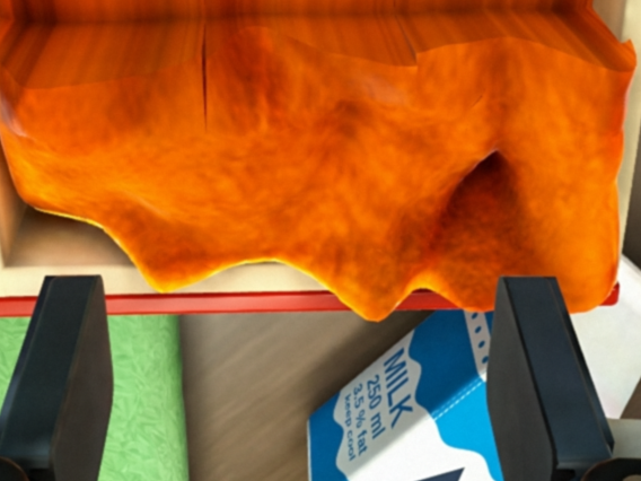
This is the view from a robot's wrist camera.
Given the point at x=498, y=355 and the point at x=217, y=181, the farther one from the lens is the point at x=217, y=181.
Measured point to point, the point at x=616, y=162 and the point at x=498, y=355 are 4.3 cm apart.
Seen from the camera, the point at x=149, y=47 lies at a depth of 18.7 cm.
